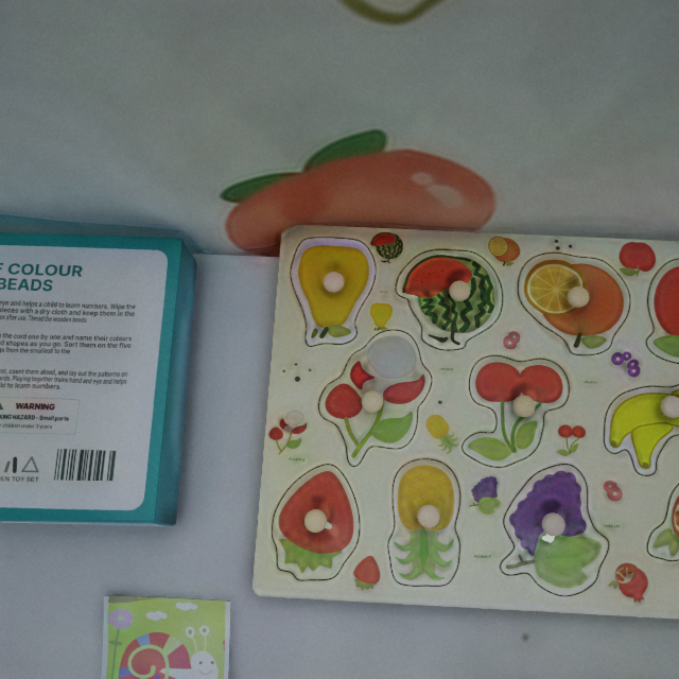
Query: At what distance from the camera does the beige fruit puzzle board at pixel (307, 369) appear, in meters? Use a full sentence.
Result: The distance from the camera to the beige fruit puzzle board at pixel (307, 369) comes out to 0.323 m.
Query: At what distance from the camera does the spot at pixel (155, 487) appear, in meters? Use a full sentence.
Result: The distance from the camera to the spot at pixel (155, 487) comes out to 0.289 m.
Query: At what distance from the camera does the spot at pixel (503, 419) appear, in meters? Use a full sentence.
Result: The distance from the camera to the spot at pixel (503, 419) comes out to 0.317 m.
